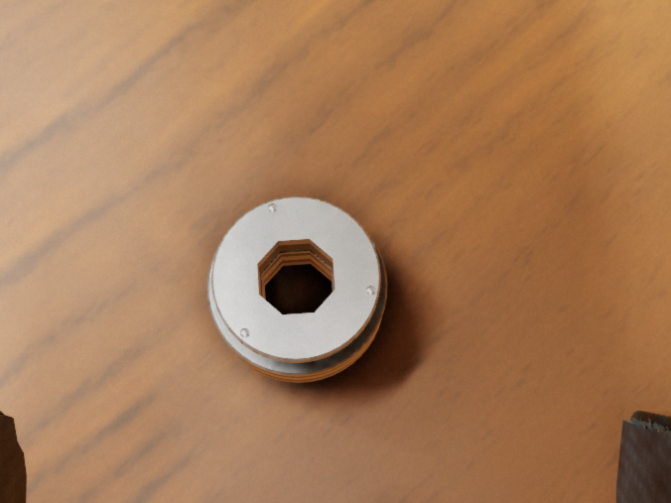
Relative to the camera, the spot at column 364, row 432 sits at a depth of 5.5 inches.
In camera coordinates, the silver grooved cylinder @ column 350, row 247 has a depth of 5.2 inches.
From the look of it, the spot at column 576, row 352 is 5.7 inches from the camera.
Of the spot at column 6, row 494 and the spot at column 72, row 311, the more remote from the camera is the spot at column 72, row 311.
A straight line from the silver grooved cylinder @ column 350, row 247 to the spot at column 6, row 494 would be 2.5 inches long.
From where the picture was taken, the spot at column 355, row 231 is about 5.2 inches away.
The z-distance from the camera to the spot at column 507, row 164 is 6.0 inches.
The spot at column 178, row 29 sits 6.2 inches from the camera.
